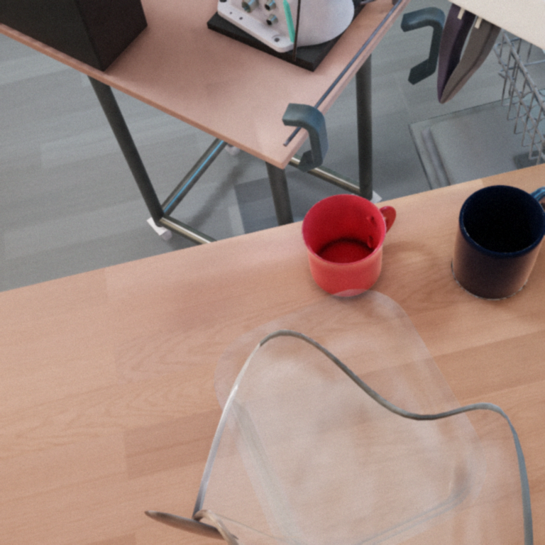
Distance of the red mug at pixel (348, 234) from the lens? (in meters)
The depth is 0.88 m.
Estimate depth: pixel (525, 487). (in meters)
Maybe 0.66 m.
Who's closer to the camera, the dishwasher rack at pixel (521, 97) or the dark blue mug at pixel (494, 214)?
The dark blue mug is closer.
